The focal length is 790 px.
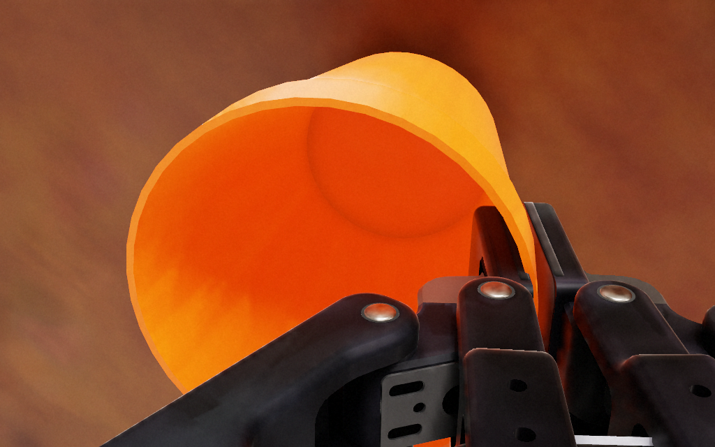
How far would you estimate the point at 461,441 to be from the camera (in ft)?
0.340

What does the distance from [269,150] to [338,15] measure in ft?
0.183

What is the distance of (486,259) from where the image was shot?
14.5 cm

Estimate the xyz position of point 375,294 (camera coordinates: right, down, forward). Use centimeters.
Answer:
(0.3, 1.1, 12.5)

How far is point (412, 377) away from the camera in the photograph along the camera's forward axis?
0.387ft

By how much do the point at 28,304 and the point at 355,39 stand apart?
6.48 inches

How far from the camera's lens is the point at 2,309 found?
0.306m

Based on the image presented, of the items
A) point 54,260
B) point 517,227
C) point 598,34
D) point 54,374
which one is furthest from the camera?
point 54,374

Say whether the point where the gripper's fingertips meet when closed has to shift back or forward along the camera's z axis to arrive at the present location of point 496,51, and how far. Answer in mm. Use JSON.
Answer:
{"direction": "forward", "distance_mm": 63}

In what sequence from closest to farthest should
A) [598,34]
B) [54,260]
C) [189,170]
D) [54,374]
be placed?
[189,170]
[598,34]
[54,260]
[54,374]

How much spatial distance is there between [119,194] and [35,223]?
0.036 meters

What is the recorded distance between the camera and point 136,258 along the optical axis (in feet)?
0.506

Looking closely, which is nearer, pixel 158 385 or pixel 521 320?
pixel 521 320

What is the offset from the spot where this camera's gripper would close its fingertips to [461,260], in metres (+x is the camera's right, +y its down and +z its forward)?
(-0.005, 0.005, 0.040)

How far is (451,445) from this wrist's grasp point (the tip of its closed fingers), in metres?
0.057

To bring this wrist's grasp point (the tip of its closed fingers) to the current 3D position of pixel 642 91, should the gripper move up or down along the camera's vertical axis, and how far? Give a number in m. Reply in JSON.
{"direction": "up", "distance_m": 0.043}

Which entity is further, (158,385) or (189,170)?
(158,385)

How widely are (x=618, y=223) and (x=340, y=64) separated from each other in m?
0.100

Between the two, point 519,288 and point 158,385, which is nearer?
point 519,288

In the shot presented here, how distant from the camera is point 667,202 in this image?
0.802 ft

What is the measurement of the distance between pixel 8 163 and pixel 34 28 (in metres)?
0.051

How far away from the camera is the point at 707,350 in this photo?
119 mm

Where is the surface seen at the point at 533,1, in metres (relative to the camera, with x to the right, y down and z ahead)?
(0.050, -0.063, 0.225)

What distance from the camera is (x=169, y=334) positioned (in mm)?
165

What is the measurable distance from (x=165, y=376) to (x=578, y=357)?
0.705 feet

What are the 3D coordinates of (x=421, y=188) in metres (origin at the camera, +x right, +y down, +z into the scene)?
(0.018, -0.010, 0.229)

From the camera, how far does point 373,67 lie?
7.02 inches
